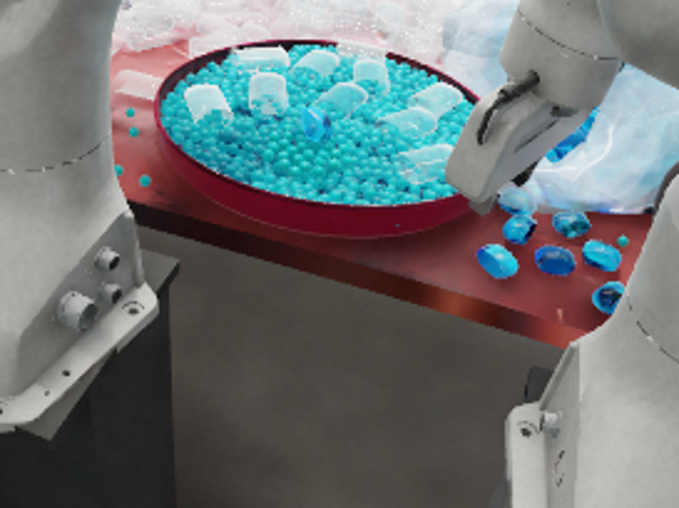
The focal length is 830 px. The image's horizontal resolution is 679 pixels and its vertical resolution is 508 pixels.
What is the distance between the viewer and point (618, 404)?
18.14 inches

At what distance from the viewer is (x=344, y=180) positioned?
724mm

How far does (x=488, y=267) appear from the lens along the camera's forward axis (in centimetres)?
71.0

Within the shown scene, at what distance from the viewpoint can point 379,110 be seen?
31.97 inches

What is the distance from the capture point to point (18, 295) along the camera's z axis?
19.80 inches

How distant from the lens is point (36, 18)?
44.2 cm

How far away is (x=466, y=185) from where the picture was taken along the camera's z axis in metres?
0.589

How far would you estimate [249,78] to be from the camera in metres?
0.843

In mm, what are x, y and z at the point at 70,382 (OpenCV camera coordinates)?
(-183, 86, 538)

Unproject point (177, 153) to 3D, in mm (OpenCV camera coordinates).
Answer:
(-140, -89, 710)

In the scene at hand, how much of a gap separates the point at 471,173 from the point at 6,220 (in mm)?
321

